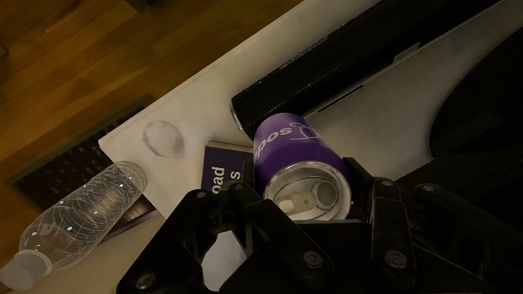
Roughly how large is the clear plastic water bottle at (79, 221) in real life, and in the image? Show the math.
Physical size ≈ 16.3 cm
Endpoints: (36, 255), (145, 170)
Size in the image = √((145 − 36)² + (255 − 170)²) = 138 px
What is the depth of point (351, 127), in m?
0.358
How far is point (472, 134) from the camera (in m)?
0.357
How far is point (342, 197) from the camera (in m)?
0.143
